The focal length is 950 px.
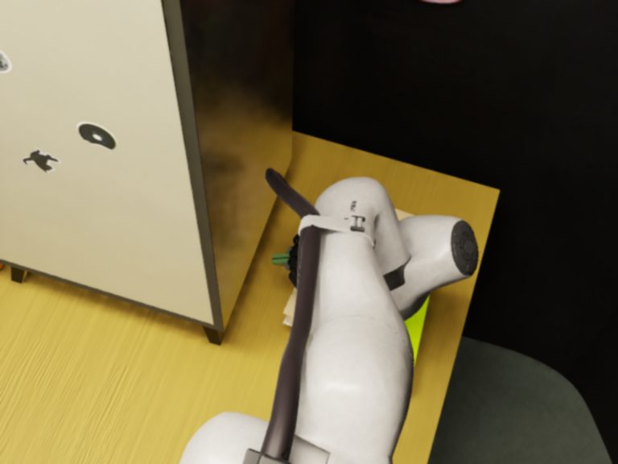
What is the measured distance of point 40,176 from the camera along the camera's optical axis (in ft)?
3.728

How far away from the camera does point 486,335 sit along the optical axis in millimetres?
2278

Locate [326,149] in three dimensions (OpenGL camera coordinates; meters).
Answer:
(0.031, 0.146, -1.689)

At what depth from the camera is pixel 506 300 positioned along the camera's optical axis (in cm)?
209.8

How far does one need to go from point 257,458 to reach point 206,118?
1.180 ft

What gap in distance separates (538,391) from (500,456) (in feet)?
0.620

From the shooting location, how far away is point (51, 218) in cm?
123.3

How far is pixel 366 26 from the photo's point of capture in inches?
58.42

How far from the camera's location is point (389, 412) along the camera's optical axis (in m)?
0.814

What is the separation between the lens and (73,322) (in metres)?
1.515

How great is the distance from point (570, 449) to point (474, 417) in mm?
231

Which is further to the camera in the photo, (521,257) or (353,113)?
(521,257)

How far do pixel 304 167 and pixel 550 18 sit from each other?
1.673ft

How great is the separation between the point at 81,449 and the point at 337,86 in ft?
2.378

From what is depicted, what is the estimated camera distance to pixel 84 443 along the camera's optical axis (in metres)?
1.422

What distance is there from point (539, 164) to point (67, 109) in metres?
0.929

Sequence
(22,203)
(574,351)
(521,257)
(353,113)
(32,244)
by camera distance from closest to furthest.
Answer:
(22,203) → (32,244) → (353,113) → (521,257) → (574,351)

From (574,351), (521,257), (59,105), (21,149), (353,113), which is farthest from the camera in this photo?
(574,351)

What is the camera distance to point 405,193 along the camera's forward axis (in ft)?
5.409

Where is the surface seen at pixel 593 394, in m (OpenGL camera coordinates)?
(0.654, -0.373, -2.189)

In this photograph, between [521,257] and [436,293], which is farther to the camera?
[521,257]

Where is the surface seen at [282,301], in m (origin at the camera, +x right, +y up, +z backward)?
(-0.042, -0.113, -1.543)

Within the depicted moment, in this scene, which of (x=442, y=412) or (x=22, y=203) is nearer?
(x=22, y=203)
